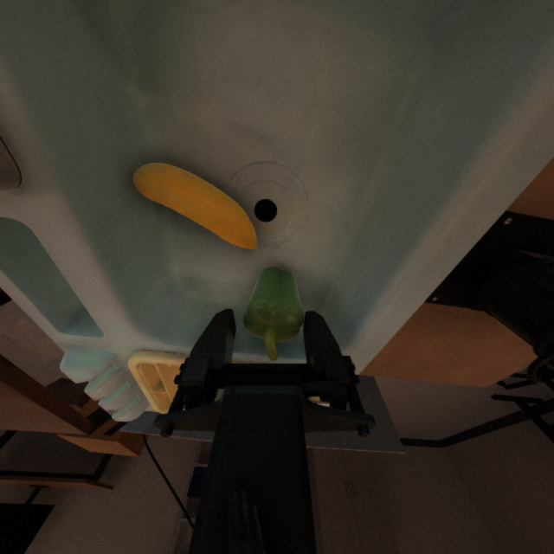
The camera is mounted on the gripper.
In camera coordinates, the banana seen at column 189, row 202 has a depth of 0.105 m.
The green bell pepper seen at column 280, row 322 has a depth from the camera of 0.120 m.
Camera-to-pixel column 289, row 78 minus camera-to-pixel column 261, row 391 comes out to 0.032 m.
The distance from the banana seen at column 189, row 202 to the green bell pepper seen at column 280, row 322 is 0.096 m.
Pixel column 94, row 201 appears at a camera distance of 0.087 m.
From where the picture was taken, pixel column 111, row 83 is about 0.086 m away.
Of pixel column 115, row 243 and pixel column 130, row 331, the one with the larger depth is pixel column 130, row 331.
